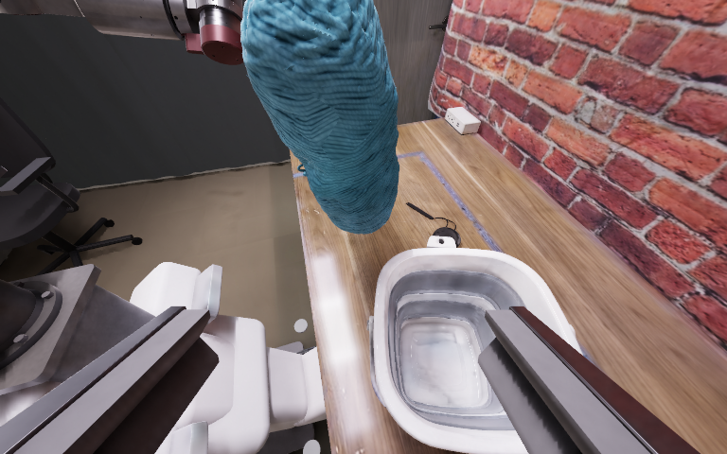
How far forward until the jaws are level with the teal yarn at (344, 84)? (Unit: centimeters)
9.4cm
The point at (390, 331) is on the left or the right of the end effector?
Right
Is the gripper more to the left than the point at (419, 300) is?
Yes
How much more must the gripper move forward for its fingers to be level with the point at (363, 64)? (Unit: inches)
3.9in
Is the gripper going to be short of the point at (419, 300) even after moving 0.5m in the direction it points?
No
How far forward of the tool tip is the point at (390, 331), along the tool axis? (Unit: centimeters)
21.9cm
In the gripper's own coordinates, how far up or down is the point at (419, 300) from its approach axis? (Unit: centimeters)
20.0cm down
